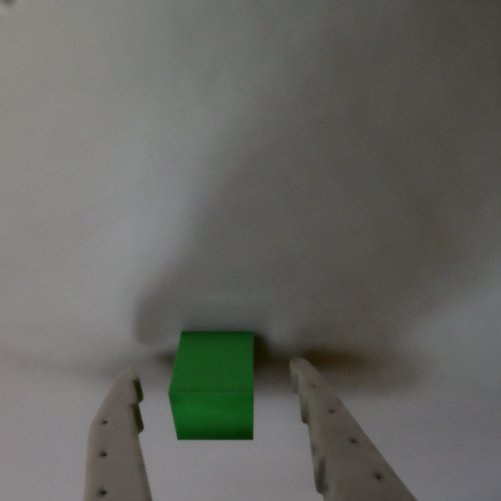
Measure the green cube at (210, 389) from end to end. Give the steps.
Actual size ≈ 3.4 cm
Edge pixels: (210, 331), (210, 439)
Apparent size = 439 - 331 = 108 px
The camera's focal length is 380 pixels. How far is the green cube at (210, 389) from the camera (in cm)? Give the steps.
Distance from the camera = focal length * actual size / apparent size = 380 * 3.4 / 108 = 12.0 cm
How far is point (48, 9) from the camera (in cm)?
7.8
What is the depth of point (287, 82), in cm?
8.6
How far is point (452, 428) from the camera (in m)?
0.163
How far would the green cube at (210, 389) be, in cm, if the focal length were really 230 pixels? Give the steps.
Distance from the camera = focal length * actual size / apparent size = 230 * 3.4 / 108 = 7.2 cm
